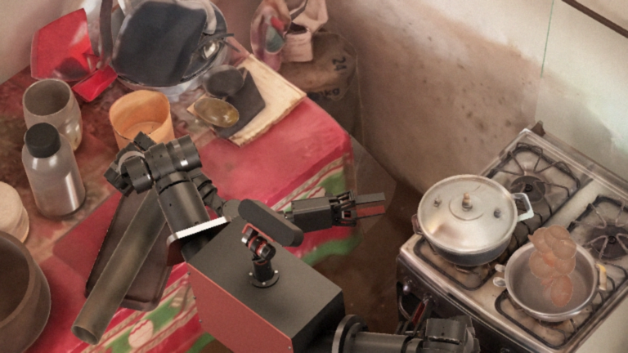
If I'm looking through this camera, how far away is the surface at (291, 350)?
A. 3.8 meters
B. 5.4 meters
A. 3.8 meters
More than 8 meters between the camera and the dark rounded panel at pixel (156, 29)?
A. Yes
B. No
B. No
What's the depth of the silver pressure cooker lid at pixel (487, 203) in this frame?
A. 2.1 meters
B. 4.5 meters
B. 4.5 meters
